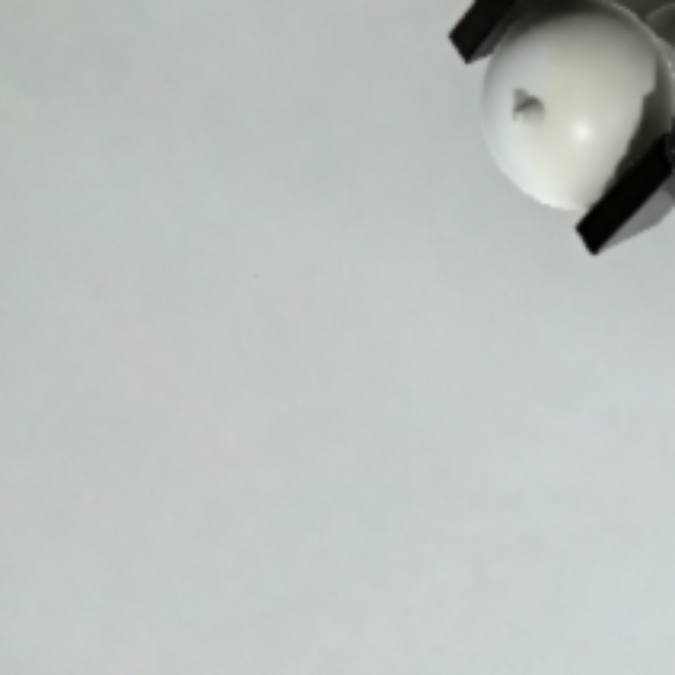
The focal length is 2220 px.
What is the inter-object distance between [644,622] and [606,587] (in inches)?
0.50

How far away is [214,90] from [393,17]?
0.056 meters

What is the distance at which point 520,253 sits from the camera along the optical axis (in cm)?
54.9

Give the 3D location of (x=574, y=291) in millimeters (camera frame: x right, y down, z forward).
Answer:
(58, -11, 544)

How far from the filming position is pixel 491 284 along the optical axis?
55.4 cm

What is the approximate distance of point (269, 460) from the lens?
59.2cm

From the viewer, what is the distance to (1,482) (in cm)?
63.3

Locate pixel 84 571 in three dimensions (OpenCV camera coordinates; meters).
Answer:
(-0.069, 0.064, 0.624)

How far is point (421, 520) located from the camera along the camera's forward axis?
573 mm

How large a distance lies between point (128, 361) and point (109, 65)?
80mm

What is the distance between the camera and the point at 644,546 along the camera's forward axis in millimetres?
546

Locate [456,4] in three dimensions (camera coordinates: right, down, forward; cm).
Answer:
(2.9, -8.2, 54.7)

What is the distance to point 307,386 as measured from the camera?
1.913 ft

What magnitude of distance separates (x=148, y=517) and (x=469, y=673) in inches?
3.95

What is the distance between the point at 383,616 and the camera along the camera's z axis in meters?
0.583

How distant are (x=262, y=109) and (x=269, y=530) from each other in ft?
0.364

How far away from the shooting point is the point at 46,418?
623 mm
